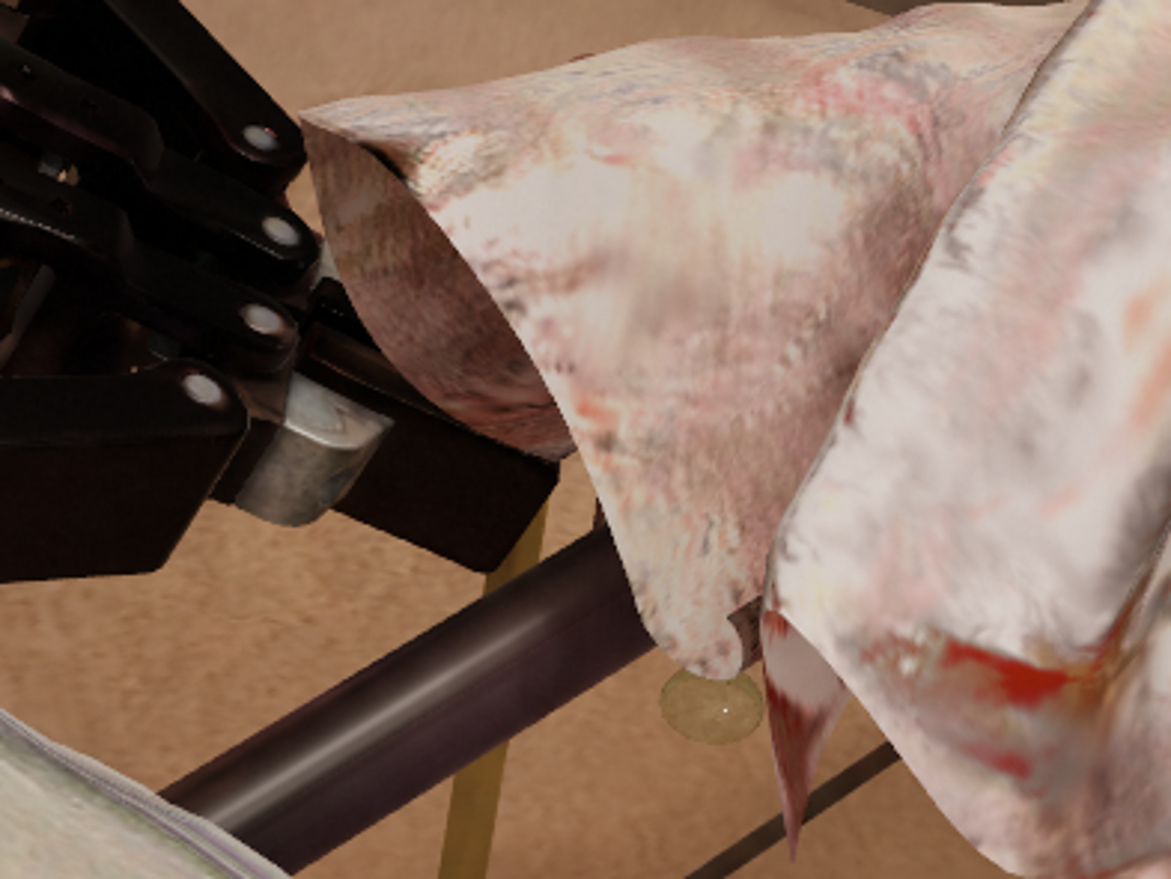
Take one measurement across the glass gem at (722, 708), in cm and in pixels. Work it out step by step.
Real span ≈ 1.9 cm
Edge pixels: (661, 702), (762, 712)
Span in the image = √((762 - 661)² + (712 - 702)²) = 101 px
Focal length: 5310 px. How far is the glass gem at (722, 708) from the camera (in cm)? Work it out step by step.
Distance from the camera = focal length × real span / span in the image = 5310 × 1.9 / 101 = 99.9 cm
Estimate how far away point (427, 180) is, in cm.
54.2
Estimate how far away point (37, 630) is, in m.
1.010
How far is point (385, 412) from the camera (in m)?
0.687
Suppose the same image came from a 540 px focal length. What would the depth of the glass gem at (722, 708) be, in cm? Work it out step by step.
Distance from the camera = focal length × real span / span in the image = 540 × 1.9 / 101 = 10.2 cm
